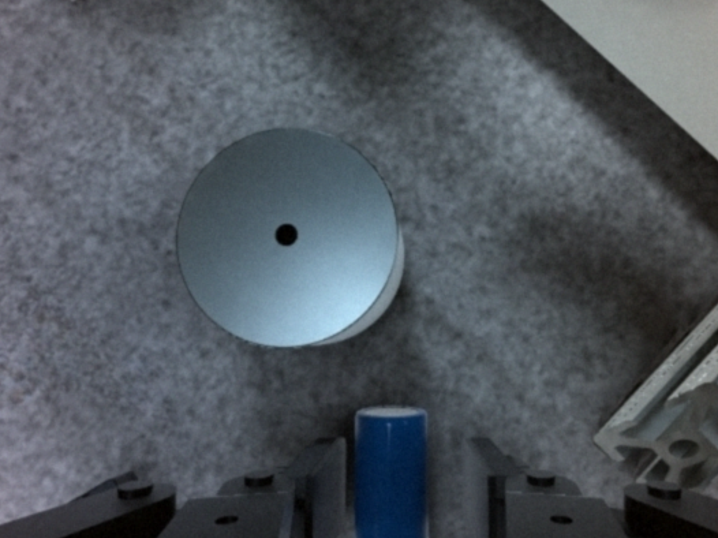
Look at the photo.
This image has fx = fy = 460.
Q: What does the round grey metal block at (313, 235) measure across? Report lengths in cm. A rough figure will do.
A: 5 centimetres
